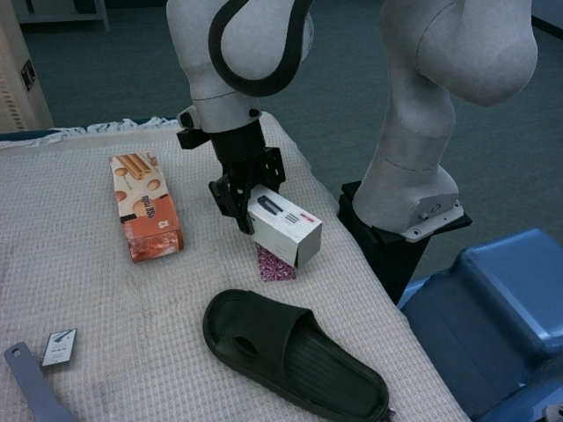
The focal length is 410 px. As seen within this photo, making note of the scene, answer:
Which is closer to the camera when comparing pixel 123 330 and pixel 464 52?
pixel 464 52

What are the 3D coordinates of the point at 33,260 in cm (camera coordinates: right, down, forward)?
(-39.6, 7.9, 66.0)

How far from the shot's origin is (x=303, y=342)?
0.581 meters

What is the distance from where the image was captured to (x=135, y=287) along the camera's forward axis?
63.5 centimetres

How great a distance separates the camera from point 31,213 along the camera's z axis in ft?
2.401

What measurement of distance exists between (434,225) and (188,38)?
1.781 feet

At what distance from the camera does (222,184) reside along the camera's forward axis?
0.569 metres

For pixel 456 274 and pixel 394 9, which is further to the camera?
pixel 456 274

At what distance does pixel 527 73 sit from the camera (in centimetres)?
49.4

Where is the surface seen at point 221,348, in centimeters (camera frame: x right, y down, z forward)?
(-8.1, 18.7, 55.5)

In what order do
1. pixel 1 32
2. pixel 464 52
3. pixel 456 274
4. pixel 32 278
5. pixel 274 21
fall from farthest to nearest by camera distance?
pixel 1 32 > pixel 456 274 > pixel 32 278 > pixel 464 52 > pixel 274 21

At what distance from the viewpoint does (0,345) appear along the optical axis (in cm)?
55.7

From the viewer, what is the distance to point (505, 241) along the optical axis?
0.738 metres

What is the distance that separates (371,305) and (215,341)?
0.249 metres

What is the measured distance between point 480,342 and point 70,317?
2.170ft

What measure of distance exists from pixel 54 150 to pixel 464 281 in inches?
33.50

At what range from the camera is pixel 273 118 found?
102.6 centimetres
